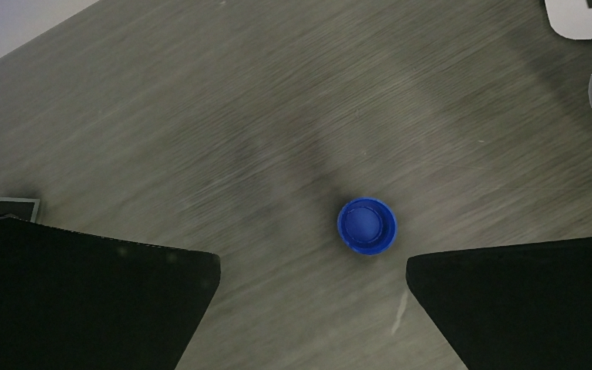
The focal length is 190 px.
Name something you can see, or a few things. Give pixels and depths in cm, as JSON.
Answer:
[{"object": "blue bottle cap", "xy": [365, 228], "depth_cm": 11.3}]

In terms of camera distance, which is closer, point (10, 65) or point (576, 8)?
point (576, 8)

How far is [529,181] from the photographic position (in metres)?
0.108

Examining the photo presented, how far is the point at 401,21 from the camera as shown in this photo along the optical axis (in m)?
0.132

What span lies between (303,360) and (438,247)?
3.99 inches

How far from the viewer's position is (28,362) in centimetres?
2.6

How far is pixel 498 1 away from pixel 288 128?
165mm

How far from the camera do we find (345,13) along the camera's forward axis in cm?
13.8

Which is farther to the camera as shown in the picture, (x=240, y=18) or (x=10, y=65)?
(x=10, y=65)

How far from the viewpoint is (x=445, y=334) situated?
65 mm

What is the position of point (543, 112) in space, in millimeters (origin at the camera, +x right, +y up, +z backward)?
(149, 43, -113)

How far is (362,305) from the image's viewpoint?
0.108 meters

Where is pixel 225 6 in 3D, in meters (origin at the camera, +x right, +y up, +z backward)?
(-0.057, 0.144, -0.152)

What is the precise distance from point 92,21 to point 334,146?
240mm

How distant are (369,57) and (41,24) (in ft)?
1.042

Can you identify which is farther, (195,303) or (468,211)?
(468,211)

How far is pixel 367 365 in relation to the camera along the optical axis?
10.4cm

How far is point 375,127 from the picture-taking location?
0.404 ft
